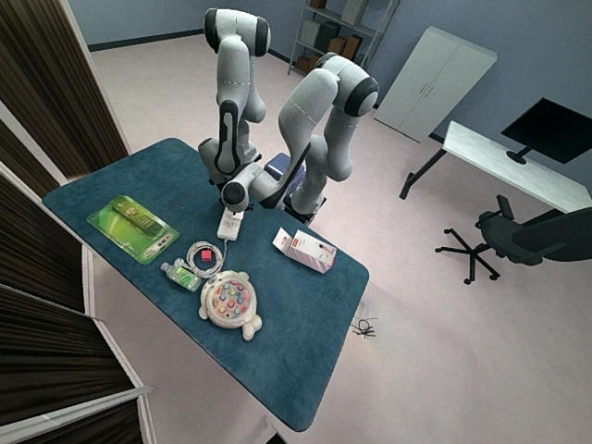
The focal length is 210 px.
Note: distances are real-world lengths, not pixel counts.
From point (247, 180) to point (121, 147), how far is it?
156.4 cm

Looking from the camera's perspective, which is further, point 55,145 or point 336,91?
point 55,145

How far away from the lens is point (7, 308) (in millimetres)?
547

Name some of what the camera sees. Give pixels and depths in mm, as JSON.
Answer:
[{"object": "white power strip", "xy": [231, 226], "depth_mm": 981}, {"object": "white box", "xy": [314, 257], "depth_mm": 953}, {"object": "green plastic package", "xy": [139, 243], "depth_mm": 796}, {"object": "coiled white power cord", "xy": [192, 266], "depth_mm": 831}]

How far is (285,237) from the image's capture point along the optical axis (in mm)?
1047

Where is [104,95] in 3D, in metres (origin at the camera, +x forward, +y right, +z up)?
(1.208, -1.252, 0.813)

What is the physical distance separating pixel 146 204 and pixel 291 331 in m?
0.881

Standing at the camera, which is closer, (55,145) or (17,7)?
(17,7)

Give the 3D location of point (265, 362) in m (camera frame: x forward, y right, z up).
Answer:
(0.754, -0.123, -0.509)

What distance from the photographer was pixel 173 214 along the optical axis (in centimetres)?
95.2

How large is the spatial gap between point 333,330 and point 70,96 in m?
1.907

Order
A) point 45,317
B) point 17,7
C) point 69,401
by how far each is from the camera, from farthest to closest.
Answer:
point 17,7
point 45,317
point 69,401

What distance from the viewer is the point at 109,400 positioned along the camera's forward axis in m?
0.684

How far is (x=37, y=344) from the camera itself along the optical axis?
1.850ft

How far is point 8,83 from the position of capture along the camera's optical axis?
865 millimetres

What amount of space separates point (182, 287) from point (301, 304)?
1.627 ft

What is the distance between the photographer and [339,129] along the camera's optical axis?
0.769 metres

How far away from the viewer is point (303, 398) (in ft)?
2.411
